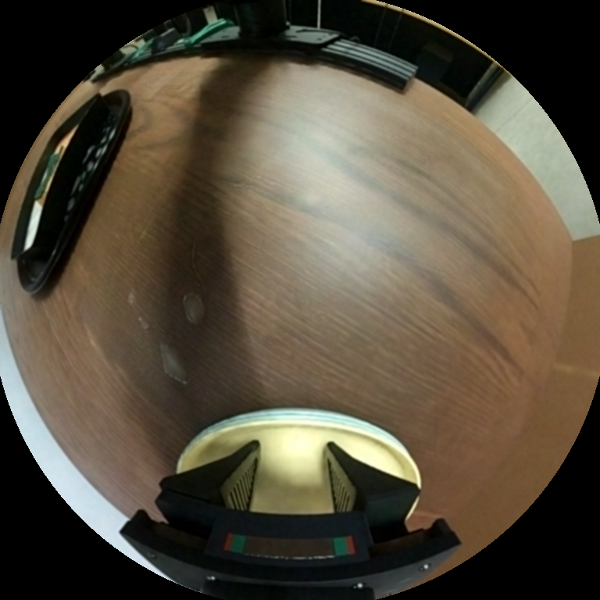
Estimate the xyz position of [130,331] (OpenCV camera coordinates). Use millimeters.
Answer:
(-140, 26, 136)

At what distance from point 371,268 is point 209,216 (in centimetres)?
11.8

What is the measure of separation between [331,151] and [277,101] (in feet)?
0.275

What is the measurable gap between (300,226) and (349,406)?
0.414 feet

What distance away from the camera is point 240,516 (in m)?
0.039

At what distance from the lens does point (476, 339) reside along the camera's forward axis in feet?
0.424

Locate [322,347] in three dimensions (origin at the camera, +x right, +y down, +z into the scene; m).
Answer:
(0.014, 0.030, 0.132)

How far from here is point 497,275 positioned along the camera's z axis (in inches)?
5.09

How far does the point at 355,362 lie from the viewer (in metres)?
0.132

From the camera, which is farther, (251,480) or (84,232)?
(84,232)

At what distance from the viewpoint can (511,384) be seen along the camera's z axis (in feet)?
0.415

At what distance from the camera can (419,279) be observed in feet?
0.431

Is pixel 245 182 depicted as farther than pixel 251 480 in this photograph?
Yes

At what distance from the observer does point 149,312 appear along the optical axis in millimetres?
136

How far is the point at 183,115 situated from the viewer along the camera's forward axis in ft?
0.456

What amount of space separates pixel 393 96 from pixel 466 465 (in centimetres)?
39.4

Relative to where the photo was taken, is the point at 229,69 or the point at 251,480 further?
the point at 229,69

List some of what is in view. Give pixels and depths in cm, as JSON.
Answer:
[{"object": "round black tray", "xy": [87, 189], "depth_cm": 12.1}, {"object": "mint green plate", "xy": [197, 439], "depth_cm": 10.5}]
